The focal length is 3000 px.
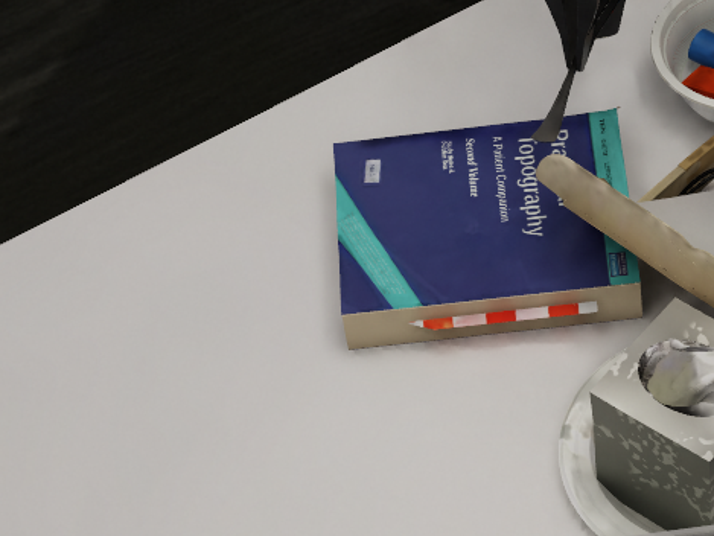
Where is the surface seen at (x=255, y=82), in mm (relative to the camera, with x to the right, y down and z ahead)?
(-125, -227, 3688)

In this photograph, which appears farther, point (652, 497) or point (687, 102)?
point (687, 102)

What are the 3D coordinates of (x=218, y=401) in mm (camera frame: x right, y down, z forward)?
(-112, 108, 2428)

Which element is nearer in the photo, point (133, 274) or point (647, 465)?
point (647, 465)

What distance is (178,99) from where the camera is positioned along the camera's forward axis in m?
3.685

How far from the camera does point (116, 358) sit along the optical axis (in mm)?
2466

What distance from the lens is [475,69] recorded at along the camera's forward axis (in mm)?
2620

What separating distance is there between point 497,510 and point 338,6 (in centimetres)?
151.6

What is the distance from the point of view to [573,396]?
2.392m

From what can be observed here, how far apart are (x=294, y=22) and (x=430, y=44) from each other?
1.116m

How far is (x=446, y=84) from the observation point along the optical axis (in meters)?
2.612

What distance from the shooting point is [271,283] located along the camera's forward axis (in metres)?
2.497

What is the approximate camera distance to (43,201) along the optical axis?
360.7cm

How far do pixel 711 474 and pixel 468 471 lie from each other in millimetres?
238

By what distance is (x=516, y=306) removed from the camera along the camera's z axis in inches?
95.03

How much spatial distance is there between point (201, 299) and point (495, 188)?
0.261 meters

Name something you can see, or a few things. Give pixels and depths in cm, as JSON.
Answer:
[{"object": "blue block", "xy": [702, 49], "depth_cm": 255.3}, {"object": "cardboard box", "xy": [663, 239], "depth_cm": 227.8}]
